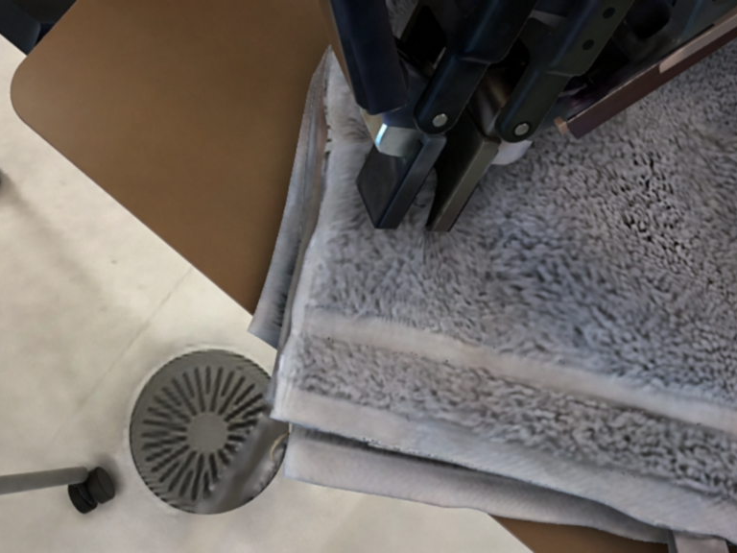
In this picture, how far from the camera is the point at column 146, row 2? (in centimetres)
Maybe 30.0 cm.
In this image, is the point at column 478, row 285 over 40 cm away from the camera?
Nope
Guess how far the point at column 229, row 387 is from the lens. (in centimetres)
I'd estimate 110.7 cm.
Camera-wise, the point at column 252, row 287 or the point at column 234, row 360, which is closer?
It looks like the point at column 252, row 287 is nearer.
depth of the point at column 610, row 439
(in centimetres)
Close to 24.1 cm.
